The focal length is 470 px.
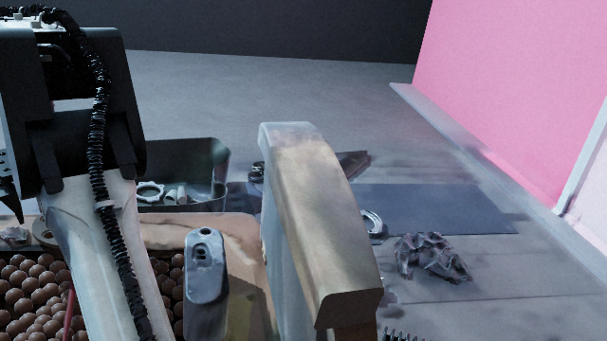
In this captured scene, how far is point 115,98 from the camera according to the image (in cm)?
36.2

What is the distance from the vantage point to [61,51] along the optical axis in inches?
13.63

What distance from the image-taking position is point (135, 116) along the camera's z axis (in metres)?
0.369

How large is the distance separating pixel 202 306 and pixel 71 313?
0.167 meters

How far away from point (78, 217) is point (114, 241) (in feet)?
0.106

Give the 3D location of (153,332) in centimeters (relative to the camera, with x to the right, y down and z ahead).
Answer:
(-9.8, 10.5, 30.3)

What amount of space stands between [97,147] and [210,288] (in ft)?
0.843

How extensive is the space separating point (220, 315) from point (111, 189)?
0.250 metres

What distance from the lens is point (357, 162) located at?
1995mm

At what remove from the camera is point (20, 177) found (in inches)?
12.77

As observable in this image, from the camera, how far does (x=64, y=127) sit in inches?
13.50

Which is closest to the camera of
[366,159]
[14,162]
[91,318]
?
[91,318]

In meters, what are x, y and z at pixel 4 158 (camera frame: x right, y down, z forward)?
(-0.383, -0.015, 0.595)

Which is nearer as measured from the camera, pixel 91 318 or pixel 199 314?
pixel 91 318

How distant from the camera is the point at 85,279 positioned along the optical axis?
0.310 meters

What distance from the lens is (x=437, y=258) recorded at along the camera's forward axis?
1.440 metres

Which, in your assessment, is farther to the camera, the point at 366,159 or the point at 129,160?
the point at 366,159

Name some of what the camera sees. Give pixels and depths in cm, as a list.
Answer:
- red toothbrush [71,300]: 56.7 cm
- dark grey rag [413,249]: 145.5 cm
